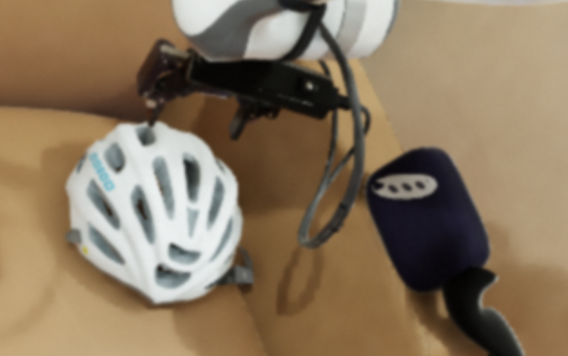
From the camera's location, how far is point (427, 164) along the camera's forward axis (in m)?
1.028

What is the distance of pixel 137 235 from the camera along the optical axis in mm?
1043

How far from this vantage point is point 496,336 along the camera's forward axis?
100.4cm

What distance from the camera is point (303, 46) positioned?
2.411ft

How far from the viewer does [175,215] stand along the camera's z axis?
1059 mm

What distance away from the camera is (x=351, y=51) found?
77.2 centimetres

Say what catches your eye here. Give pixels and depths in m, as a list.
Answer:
- golf club cover (407, 187): 1.027 m
- white helmet (187, 202): 1.073 m

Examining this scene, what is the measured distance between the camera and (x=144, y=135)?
1.145 metres

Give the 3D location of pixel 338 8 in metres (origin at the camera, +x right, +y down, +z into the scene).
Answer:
(0.040, -0.128, 0.732)

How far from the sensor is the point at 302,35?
72.7cm
